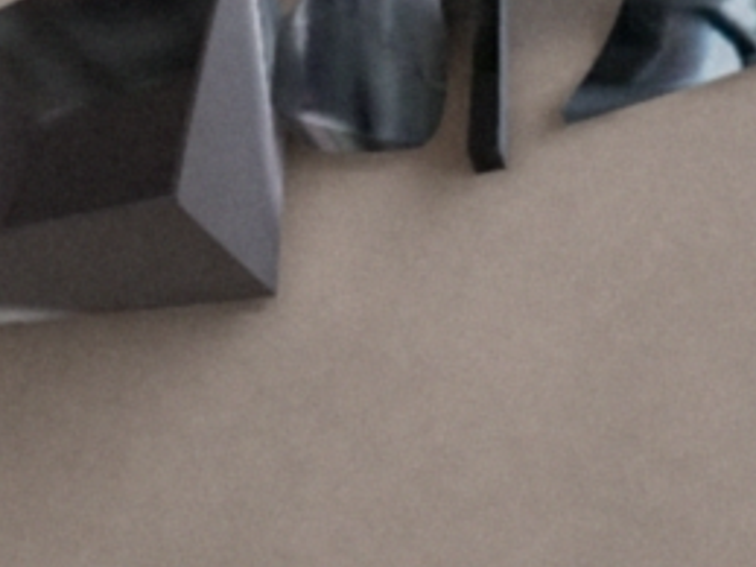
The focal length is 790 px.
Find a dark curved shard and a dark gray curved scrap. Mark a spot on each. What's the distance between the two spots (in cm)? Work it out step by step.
Dark curved shard: at (699, 18), depth: about 38.7 cm
Dark gray curved scrap: at (360, 89), depth: about 42.5 cm
Difference in the image plane: about 18.0 cm
Depth difference = 42.5 - 38.7 = 3.8 cm
Straight-line distance = sqrt(difference in the image plane^2 + depth difference^2) = sqrt(18.0^2 + 3.8^2) = 18.4 cm
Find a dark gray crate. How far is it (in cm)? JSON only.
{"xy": [83, 138], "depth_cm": 53.4}
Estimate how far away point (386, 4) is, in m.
0.455
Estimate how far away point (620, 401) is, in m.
0.289
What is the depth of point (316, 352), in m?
0.351
